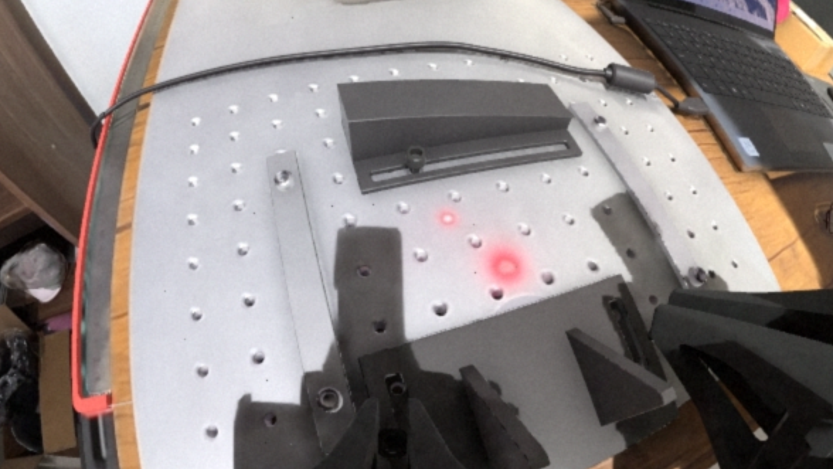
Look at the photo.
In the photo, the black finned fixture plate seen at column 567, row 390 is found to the right of the gripper.
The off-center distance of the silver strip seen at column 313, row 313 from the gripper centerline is 32 millimeters left.
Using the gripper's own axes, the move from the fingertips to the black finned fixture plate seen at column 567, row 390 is 67 millimeters right, 15 millimeters down and 25 millimeters forward.
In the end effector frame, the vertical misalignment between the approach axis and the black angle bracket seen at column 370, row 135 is 67 millimeters up.
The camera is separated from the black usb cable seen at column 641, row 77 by 201 millimeters.
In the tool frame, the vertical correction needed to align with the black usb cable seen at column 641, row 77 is 117 millimeters up.
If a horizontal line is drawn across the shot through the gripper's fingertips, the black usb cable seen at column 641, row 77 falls above it.
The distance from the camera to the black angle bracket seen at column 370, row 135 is 170 millimeters.
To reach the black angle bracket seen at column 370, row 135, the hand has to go left.
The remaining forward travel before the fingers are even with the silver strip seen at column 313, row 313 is 48 millimeters.
